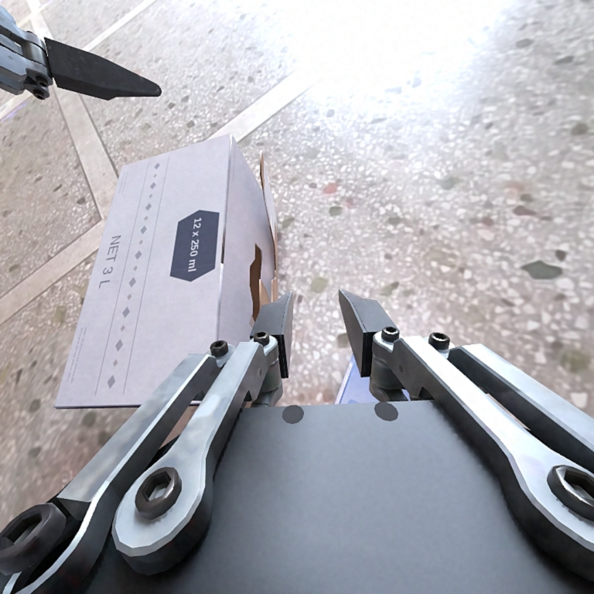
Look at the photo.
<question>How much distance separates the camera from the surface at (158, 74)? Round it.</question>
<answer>68 cm.</answer>
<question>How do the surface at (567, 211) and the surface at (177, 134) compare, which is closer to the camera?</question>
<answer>The surface at (567, 211).</answer>
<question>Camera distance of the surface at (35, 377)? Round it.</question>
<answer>42 cm.</answer>
